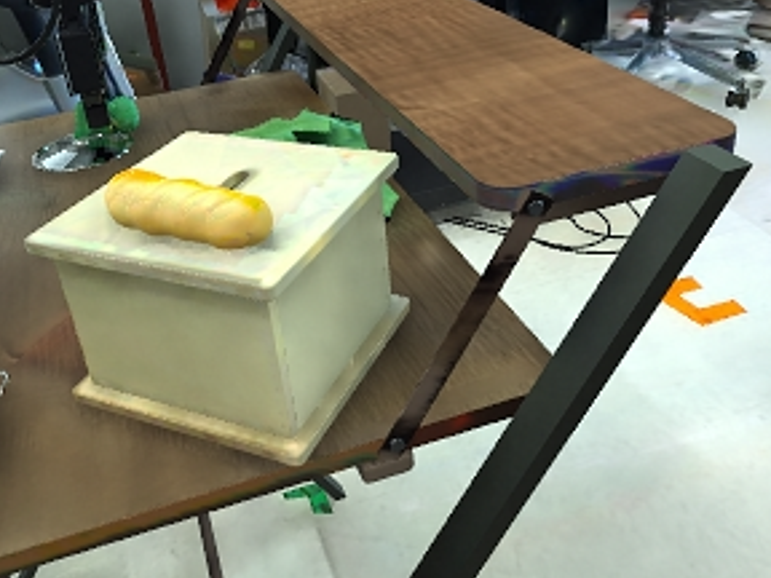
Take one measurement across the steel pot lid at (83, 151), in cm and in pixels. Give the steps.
Actual size ≈ 9.8 cm
Endpoints: (34, 154), (131, 149)
Size in pixels = √((131 - 34)² + (154 - 149)²) = 97 px
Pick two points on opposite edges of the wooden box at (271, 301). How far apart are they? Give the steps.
Actual size ≈ 20.4 cm
Endpoints: (61, 279), (406, 315)
Size in pixels = √((406 - 61)² + (315 - 279)²) = 347 px
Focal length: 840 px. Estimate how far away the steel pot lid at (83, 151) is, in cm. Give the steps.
Depth = focal length · actual size / size in pixels = 840 · 9.8 / 97 = 84.9 cm
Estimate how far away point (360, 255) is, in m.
0.48
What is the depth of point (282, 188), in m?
0.46
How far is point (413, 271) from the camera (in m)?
0.58
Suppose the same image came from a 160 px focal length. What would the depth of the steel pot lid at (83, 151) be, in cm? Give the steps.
Depth = focal length · actual size / size in pixels = 160 · 9.8 / 97 = 16.2 cm
